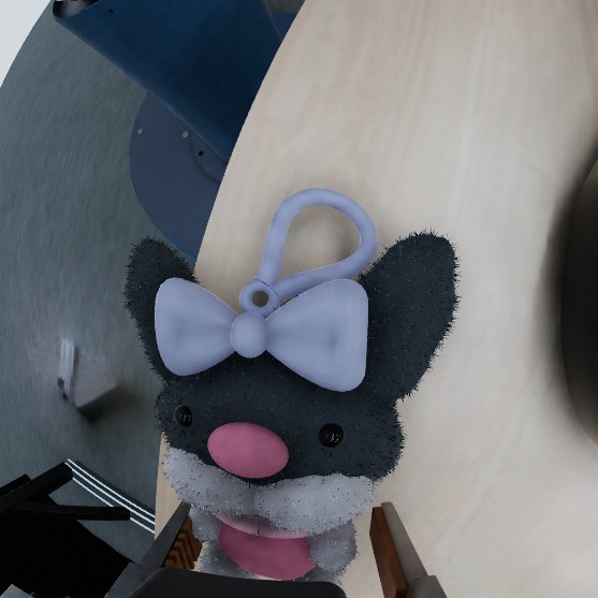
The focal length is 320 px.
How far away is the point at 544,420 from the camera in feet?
0.316

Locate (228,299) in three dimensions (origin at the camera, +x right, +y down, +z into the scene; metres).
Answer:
(-0.027, 0.000, 0.120)

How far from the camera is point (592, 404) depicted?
7.4 cm

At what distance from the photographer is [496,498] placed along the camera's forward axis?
3.98 inches

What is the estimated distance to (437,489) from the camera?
4.19 inches

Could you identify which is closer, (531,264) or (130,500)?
(531,264)

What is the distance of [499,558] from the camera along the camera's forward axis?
0.100m

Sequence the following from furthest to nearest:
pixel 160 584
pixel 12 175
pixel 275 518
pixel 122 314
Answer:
pixel 12 175, pixel 122 314, pixel 275 518, pixel 160 584

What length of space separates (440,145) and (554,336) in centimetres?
8.4

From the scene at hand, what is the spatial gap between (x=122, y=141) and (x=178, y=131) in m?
0.527

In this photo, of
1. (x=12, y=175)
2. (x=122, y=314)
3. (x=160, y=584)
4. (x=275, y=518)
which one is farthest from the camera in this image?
(x=12, y=175)

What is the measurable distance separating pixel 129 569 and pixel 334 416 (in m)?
0.068

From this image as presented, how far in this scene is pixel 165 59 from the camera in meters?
0.207

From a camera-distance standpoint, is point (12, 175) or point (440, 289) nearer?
point (440, 289)

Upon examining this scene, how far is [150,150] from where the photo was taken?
1.735 ft

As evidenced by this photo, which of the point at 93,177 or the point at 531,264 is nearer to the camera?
the point at 531,264

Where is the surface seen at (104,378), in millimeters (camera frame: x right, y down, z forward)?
(-642, 257, 905)

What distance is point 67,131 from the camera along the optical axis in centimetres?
91.6

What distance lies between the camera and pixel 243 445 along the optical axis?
64 mm

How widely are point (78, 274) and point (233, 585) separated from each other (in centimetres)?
115.5

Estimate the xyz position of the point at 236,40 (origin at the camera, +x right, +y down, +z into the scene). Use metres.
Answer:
(-0.058, -0.235, 0.223)

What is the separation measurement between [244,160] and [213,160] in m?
0.434
